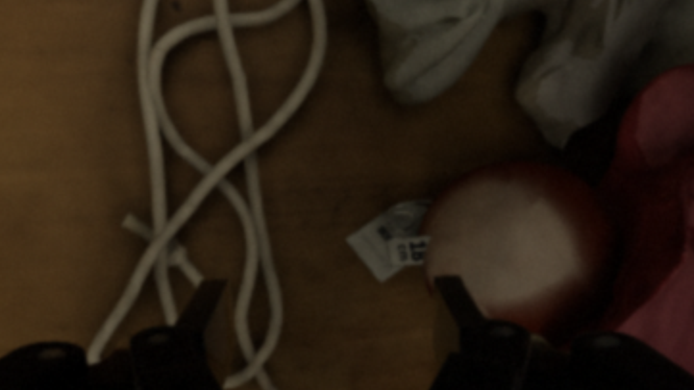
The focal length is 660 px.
(1) Depth of the pink cloth near <689, 191> from the viewer?
Solution: 199 mm
(2) The surface at <527, 52>: less than 400 mm from camera?
Solution: yes
(3) Estimate the distance between the camera and the surface at <277, 148>.
Solution: 277 mm
